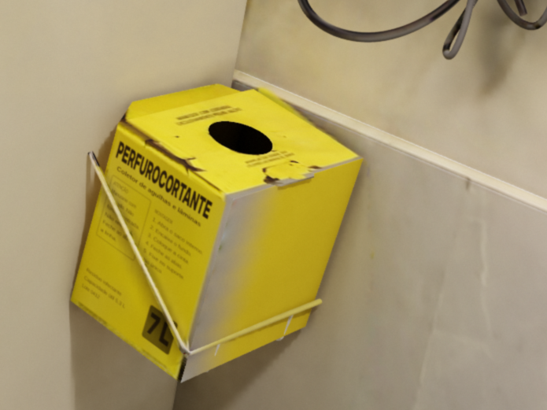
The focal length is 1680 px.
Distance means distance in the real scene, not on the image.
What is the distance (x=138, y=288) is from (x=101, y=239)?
0.223 ft

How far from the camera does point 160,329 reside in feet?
5.70

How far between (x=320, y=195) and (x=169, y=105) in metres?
0.19

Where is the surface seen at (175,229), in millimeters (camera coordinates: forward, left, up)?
(1697, 99, -25)

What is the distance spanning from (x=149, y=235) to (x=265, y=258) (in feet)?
0.41

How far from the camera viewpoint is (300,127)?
183.3 centimetres

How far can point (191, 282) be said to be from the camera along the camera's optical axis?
1.70m

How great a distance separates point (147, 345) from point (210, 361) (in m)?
0.07

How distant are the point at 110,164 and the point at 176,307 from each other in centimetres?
16.3

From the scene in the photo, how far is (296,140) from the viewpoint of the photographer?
1801 mm

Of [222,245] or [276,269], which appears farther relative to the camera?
[276,269]

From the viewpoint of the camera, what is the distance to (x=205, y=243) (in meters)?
1.68

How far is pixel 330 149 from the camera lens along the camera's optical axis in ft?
5.93

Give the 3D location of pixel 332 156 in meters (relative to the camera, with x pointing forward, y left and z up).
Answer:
(1.793, -0.063, 0.052)

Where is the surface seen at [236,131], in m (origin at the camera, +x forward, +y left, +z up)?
(1.889, 0.042, 0.082)

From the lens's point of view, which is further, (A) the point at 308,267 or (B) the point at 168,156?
(A) the point at 308,267

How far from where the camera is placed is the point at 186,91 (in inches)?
72.13

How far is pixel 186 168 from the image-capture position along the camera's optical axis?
5.484 ft

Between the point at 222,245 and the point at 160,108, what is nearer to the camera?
the point at 222,245

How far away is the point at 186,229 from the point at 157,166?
0.231 ft

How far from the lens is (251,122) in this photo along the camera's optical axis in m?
1.81
